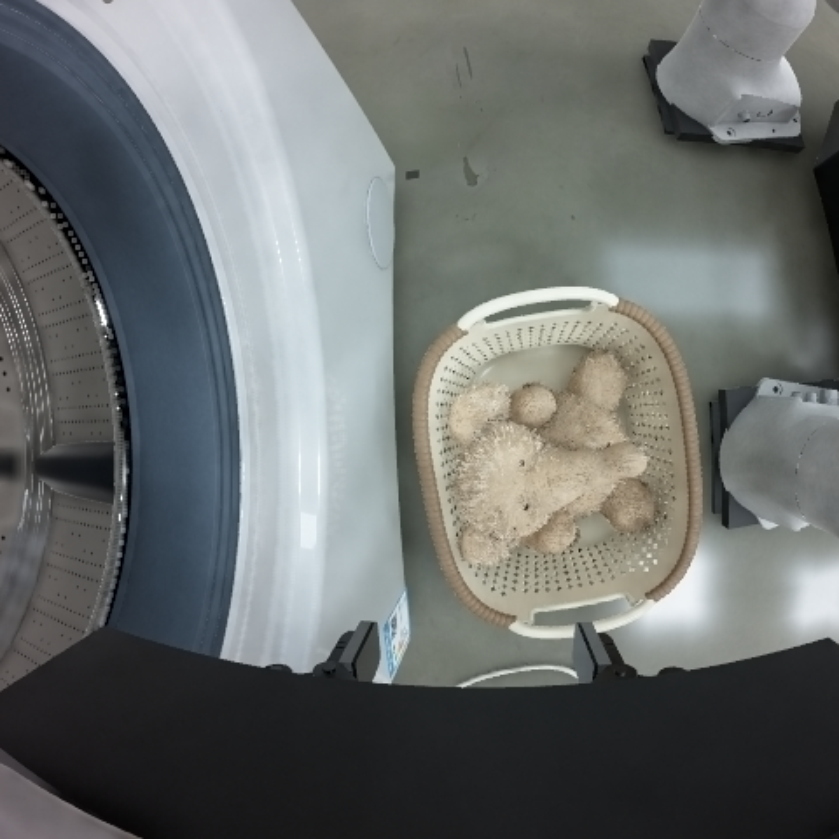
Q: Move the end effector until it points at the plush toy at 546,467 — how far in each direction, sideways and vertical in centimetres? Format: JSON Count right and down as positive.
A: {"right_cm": 5.6, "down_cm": -4.6}
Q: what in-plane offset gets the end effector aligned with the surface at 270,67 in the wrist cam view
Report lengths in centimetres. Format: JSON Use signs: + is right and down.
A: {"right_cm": -12.6, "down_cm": -30.8}
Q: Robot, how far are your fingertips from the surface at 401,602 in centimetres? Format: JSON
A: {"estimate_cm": 33.5}
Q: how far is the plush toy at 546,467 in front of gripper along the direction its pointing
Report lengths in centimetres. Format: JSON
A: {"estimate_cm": 19.6}
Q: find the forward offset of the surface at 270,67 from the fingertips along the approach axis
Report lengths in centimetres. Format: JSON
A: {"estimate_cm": 2.4}
